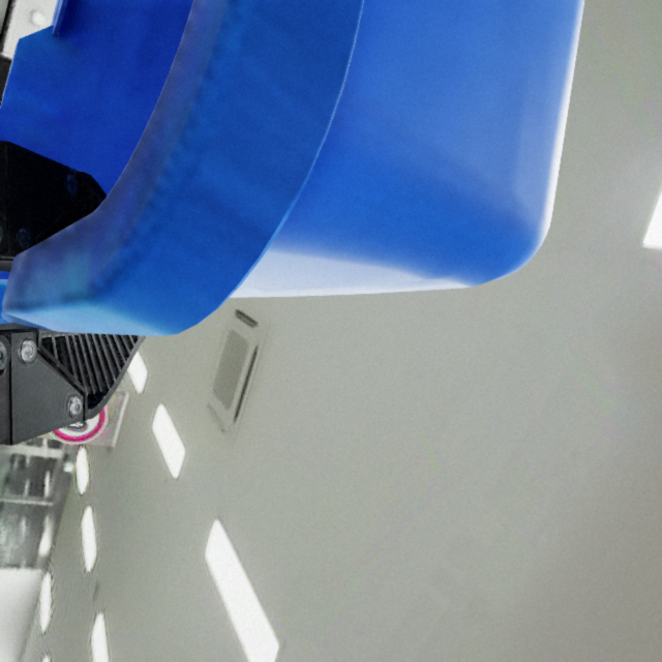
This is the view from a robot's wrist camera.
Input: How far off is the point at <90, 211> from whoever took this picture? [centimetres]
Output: The camera is 15.6 cm from the point at <90, 211>.
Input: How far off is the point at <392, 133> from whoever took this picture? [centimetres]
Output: The camera is 7.2 cm from the point at <392, 133>.
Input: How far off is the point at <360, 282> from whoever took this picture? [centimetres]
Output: The camera is 11.2 cm from the point at <360, 282>.
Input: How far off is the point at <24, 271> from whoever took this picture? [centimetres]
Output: The camera is 8.8 cm from the point at <24, 271>.
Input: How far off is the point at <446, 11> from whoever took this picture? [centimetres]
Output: The camera is 7.7 cm from the point at <446, 11>.
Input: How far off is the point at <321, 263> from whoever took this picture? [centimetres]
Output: The camera is 9.0 cm from the point at <321, 263>.
